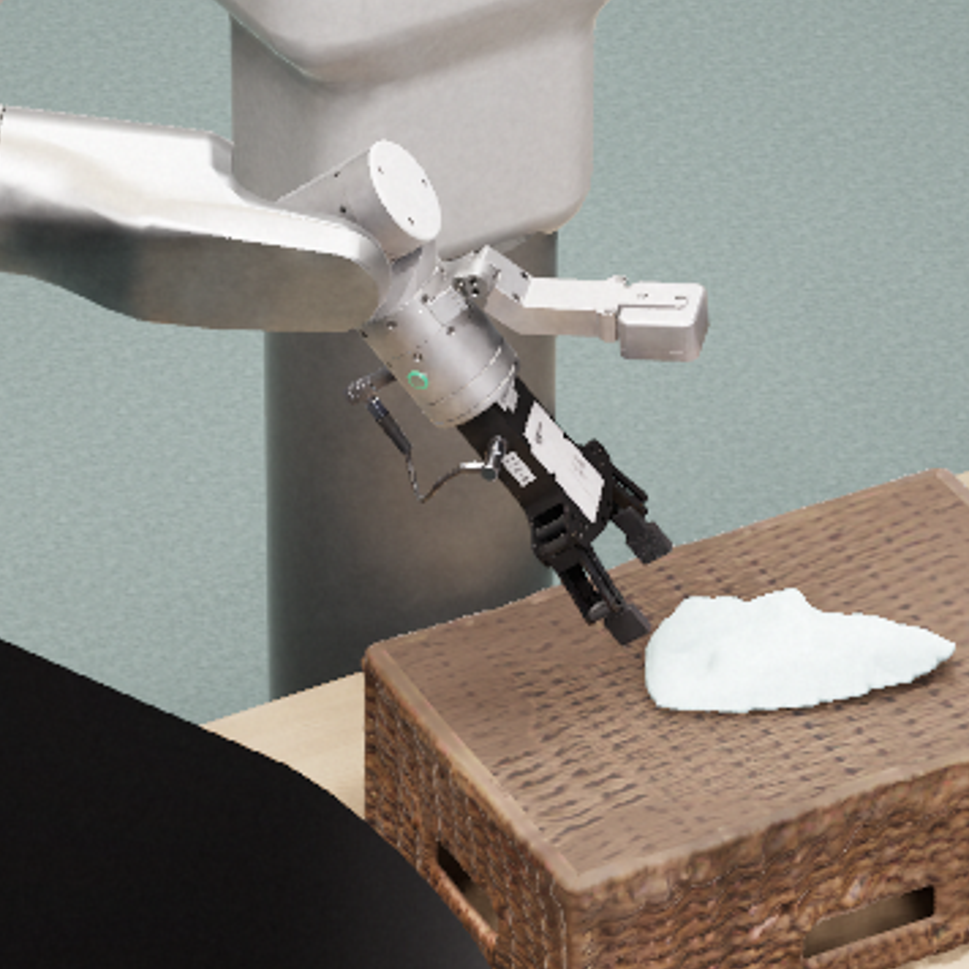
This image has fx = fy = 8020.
**how long the pale mint cloth near (741, 641) in real life
(Unit: m)**
~0.16 metres.

